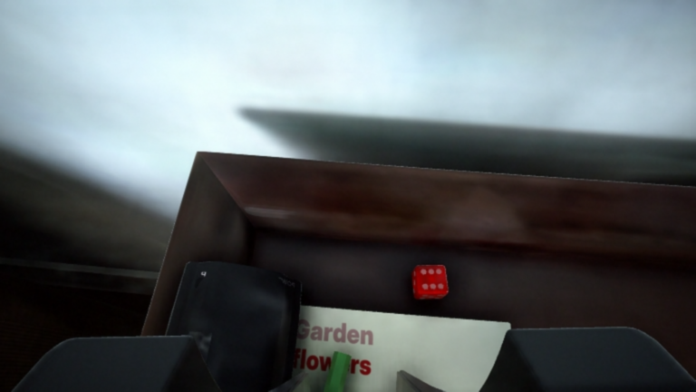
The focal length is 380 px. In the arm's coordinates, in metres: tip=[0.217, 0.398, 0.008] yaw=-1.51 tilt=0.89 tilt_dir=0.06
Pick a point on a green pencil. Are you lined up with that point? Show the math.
Green pencil: pixel (338, 366)
Going straight down, the gripper lands at: (352, 380)
Gap right in the image ≈ -0.007 m
Gap up in the image ≈ 0.005 m
Image right, in the arm's axes = (cos(yaw), sin(yaw)) = (cos(-1.51), sin(-1.51)) = (0.061, -0.998)
Image up, in the arm's axes = (-sin(yaw), cos(yaw)) = (0.998, 0.061)
Move = gap right × image right + gap up × image up = -0.007 × (0.061, -0.998) + 0.005 × (0.998, 0.061) = (0.005, 0.007) m
Goal = tip + move = (0.217, 0.398) + (0.005, 0.007) = (0.222, 0.405) m
Length of the move = √(0.005² + 0.007²) = 0.009 m
Lined up (within 0.02 m)? 0.009 < 0.02, so yes
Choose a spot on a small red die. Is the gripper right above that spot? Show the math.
Small red die: pixel (436, 286)
Going straight down, the gripper lands at: (352, 380)
Gap right in the image ≈ 0.039 m
Gap up in the image ≈ 0.038 m
Image right, in the arm's axes = (cos(yaw), sin(yaw)) = (cos(-1.51), sin(-1.51)) = (0.061, -0.998)
Image up, in the arm's axes = (-sin(yaw), cos(yaw)) = (0.998, 0.061)
Move = gap right × image right + gap up × image up = 0.039 × (0.061, -0.998) + 0.038 × (0.998, 0.061) = (0.040, -0.037) m
Goal = tip + move = (0.217, 0.398) + (0.040, -0.037) = (0.257, 0.361) m
Length of the move = √(0.040² + (-0.037)²) = 0.054 m
Lined up (within 0.02 m)? 0.054 ≥ 0.02, so no
